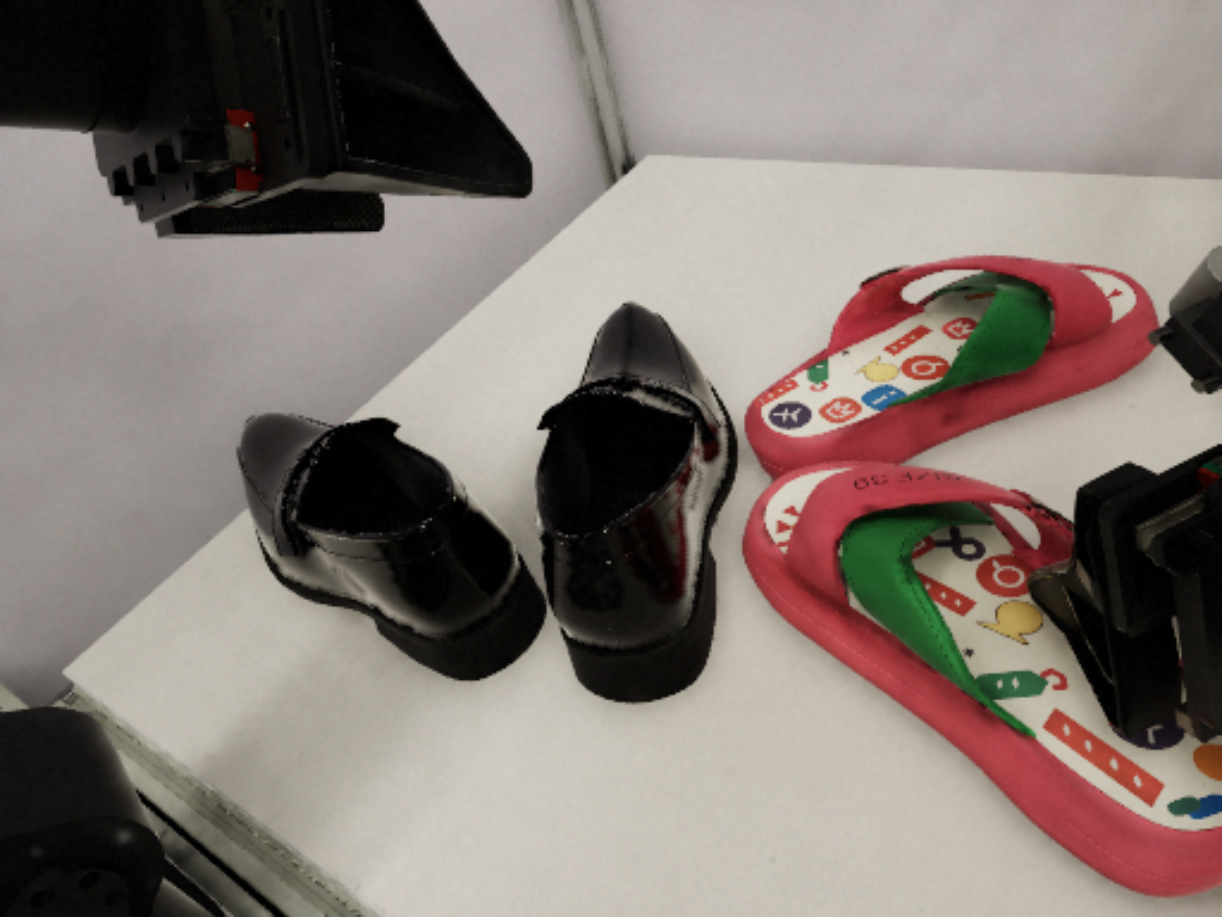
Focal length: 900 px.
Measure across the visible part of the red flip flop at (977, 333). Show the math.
Physical size ≈ 26.0 cm
Opposite edges: (745, 424), (1128, 275)
Apparent size = sqrt((1128 - 745)^2 + (424 - 275)^2) = 411 px
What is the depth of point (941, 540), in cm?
43.6
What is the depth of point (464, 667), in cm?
47.5
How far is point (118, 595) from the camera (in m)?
0.648
